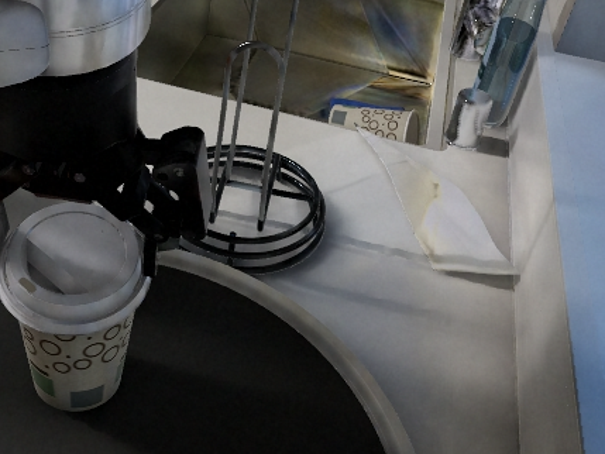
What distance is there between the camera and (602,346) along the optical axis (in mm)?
526

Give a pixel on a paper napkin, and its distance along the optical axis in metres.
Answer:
[437,229], 0.763 metres

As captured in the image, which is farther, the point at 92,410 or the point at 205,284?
the point at 205,284

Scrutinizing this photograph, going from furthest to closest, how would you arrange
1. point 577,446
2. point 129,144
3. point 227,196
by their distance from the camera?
point 227,196 → point 577,446 → point 129,144

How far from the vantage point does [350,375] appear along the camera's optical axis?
567mm

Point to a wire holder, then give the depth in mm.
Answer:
[272,175], 723 mm

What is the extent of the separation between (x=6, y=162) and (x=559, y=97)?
24.20 inches

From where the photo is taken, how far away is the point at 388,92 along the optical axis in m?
1.402

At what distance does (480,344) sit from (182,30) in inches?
33.62

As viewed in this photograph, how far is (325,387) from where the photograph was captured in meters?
0.562

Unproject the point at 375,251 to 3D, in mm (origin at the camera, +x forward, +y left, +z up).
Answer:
(727, -69, -23)

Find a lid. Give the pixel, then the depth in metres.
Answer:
(74, 237), 0.445 metres

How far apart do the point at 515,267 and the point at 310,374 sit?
0.861 feet

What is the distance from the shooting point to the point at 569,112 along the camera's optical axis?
791mm

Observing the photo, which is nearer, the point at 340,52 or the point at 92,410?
the point at 92,410

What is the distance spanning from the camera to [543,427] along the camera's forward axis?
53.2 centimetres

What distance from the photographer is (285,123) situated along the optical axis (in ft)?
2.896

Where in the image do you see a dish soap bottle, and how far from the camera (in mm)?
(514, 52), 881 mm

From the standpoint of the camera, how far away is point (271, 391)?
550mm

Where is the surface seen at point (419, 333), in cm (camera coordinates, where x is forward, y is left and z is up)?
(65.2, -9.8, -8.9)

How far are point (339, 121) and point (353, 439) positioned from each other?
2.387 ft
